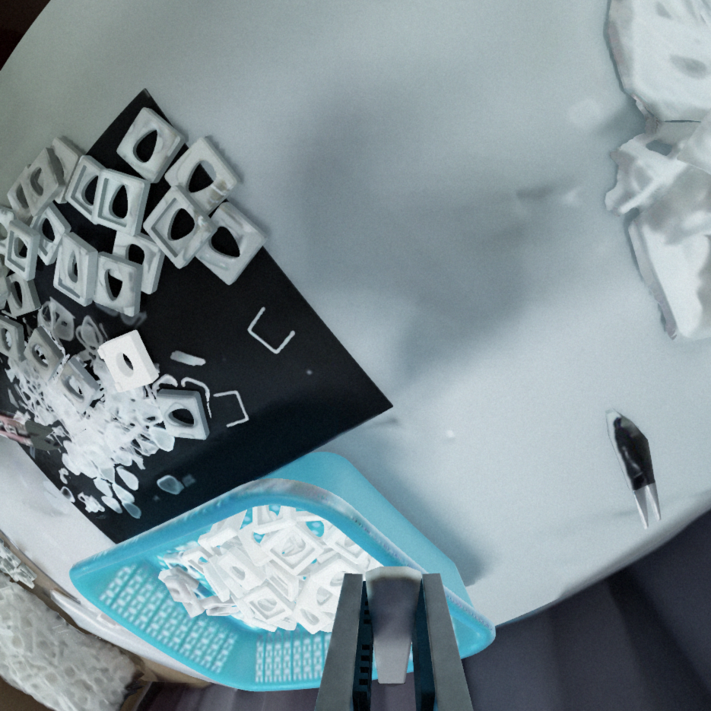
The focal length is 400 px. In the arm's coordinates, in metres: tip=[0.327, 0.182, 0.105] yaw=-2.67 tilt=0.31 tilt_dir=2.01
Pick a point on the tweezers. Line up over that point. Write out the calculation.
Tweezers: at (631, 454)
Going straight down, the gripper lands at: (392, 417)
Offset right in the image ≈ 0.160 m
Offset up in the image ≈ -0.038 m
Image right, in the arm's axes = (cos(yaw), sin(yaw)) = (cos(-2.67), sin(-2.67)) = (-0.891, -0.454)
Image up, in the arm's axes = (-sin(yaw), cos(yaw)) = (0.454, -0.891)
Move = offset right × image right + offset up × image up = 0.160 × (-0.891, -0.454) + (-0.038) × (0.454, -0.891) = (-0.160, -0.039) m
Target = tip + move = (0.327, 0.182) + (-0.160, -0.039) = (0.167, 0.143) m
Distance to move = √((-0.160)² + (-0.039)²) = 0.165 m
Lined up already (within 0.02 m)? 0.165 ≥ 0.02, so no
